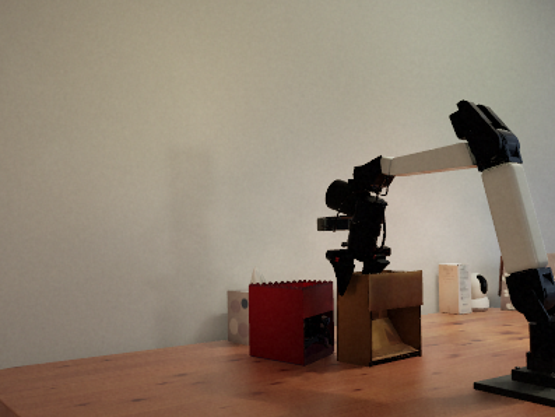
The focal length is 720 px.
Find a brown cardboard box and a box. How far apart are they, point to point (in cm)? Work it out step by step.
Brown cardboard box: at (386, 316), depth ≈ 156.4 cm
Box: at (449, 291), depth ≈ 218.8 cm
Difference across the image ≈ 21.5 cm
Depth difference = 218.8 - 156.4 = 62.4 cm
Distance = √(difference across the image² + depth difference²) = √(21.5² + 62.4²) = 66.0 cm
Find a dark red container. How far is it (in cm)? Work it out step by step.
Position in the image: (284, 328)
Opposite edges: (249, 323), (333, 323)
Span in the image = 333 - 249 = 84 px
Real span ≈ 18.1 cm
Depth = focal length · real span / span in the image = 720 · 18.1 / 84 = 155.1 cm
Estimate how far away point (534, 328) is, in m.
1.181
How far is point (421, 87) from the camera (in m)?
2.248
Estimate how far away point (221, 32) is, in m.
1.836
